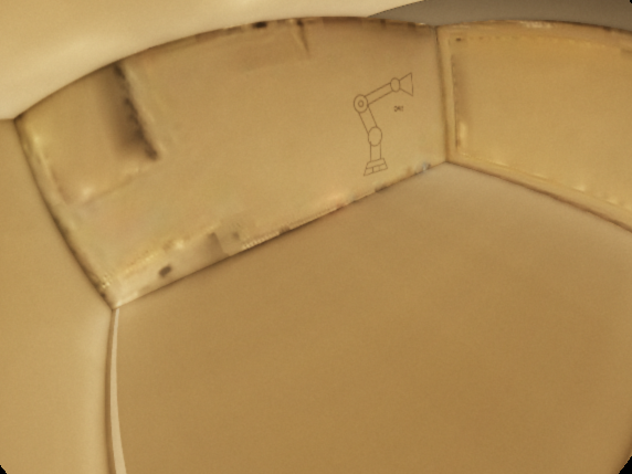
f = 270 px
In the real scene, the spot at x=540, y=246 and the spot at x=561, y=120 are separated by 24 centimeters, point to point.
Along the camera's viewing axis, the spot at x=540, y=246 is 28 centimeters out.
Relative to the camera, the spot at x=390, y=456 sits at a depth of 15 centimeters.
Looking at the spot at x=171, y=325 and the spot at x=433, y=63, what sits nearer the lens is the spot at x=171, y=325.
The spot at x=486, y=67 is at a depth of 37 centimeters.
The spot at x=462, y=83 appears at a camera distance of 44 centimeters.
From the spot at x=462, y=83 to the spot at x=390, y=456 it is 61 centimeters.
Measured in 3D, the distance from the spot at x=486, y=67 to the spot at x=171, y=325 is 68 centimeters.
